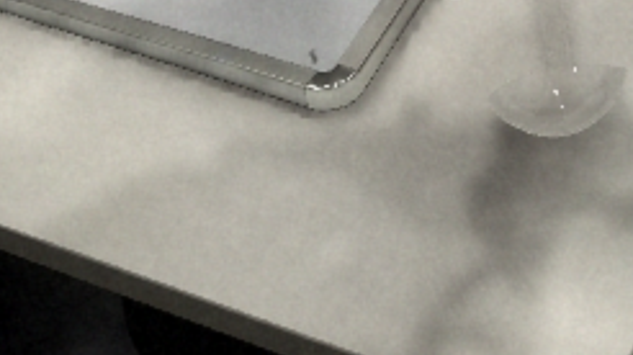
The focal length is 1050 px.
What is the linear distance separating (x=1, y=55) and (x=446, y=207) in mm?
277

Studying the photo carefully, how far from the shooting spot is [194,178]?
511 mm

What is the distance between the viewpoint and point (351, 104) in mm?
524

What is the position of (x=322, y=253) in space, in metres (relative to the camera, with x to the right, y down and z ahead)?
(0.003, 0.034, 0.472)

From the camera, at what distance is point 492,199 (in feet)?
1.56

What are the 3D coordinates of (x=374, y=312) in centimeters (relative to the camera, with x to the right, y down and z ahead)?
(2.4, 5.7, 44.9)

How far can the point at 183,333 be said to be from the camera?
51.63 inches

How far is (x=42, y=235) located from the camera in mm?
504

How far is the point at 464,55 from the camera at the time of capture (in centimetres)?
53.2

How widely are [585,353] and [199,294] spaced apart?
165 millimetres

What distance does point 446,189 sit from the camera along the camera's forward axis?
48.3 centimetres

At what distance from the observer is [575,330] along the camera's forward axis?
1.410 ft

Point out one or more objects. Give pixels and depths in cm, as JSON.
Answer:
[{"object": "clear ladle", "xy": [521, 101], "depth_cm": 46.3}]
